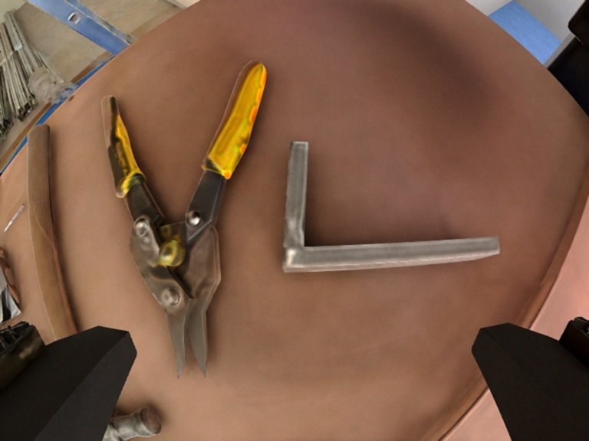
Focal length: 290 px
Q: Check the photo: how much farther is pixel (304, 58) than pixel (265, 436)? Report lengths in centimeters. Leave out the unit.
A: 7.4
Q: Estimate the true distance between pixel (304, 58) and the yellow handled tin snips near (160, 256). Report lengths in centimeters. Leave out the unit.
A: 20.3
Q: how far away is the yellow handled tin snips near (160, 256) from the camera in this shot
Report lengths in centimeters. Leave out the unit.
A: 17.2
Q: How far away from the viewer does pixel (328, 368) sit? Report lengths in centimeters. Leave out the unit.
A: 17.2
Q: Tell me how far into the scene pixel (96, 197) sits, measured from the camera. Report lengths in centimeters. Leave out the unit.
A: 20.5
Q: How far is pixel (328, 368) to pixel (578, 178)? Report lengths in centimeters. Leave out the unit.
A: 31.8
